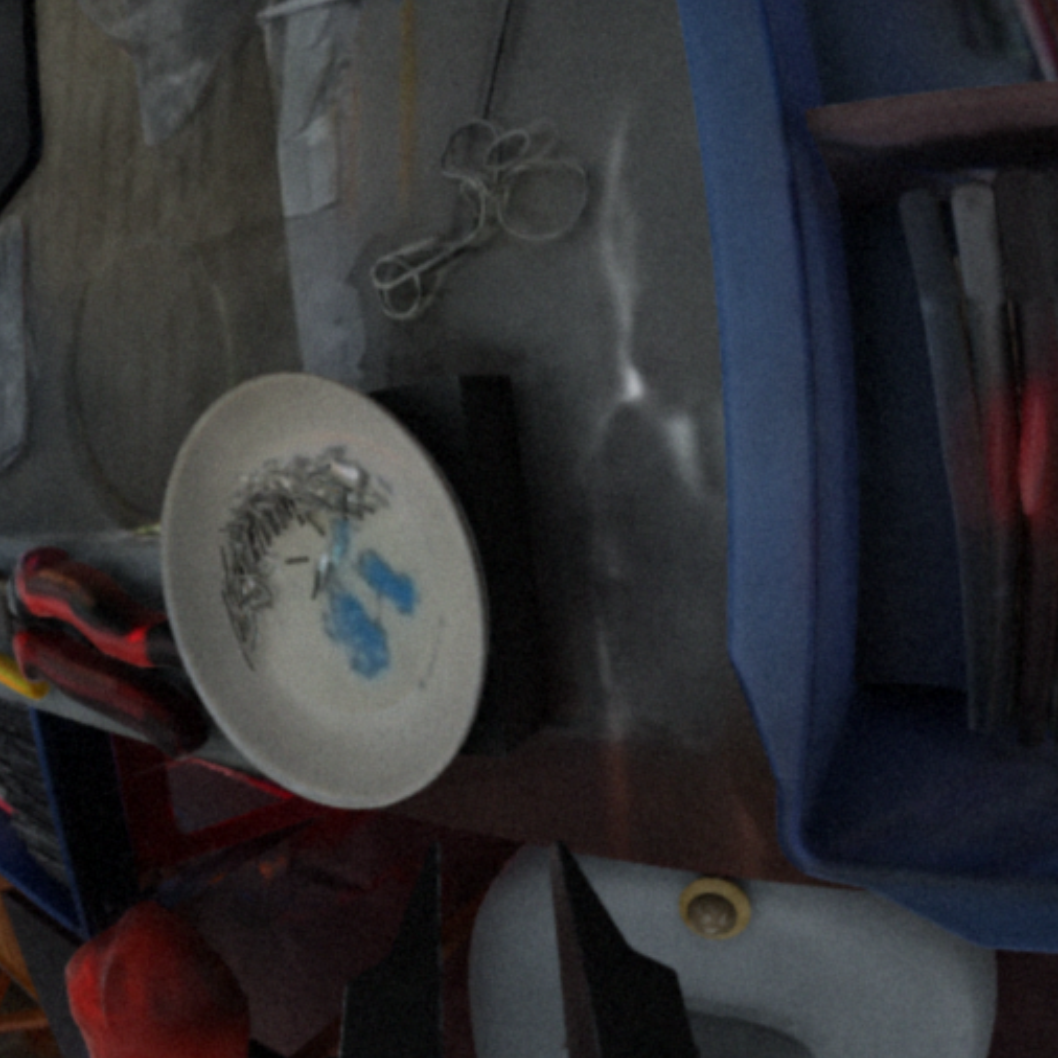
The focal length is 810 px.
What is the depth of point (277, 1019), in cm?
141.3
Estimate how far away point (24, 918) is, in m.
0.83
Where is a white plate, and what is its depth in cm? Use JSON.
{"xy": [360, 732], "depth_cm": 23.0}
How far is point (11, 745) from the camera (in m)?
0.69
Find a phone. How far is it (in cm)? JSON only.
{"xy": [5, 36], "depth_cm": 35.5}
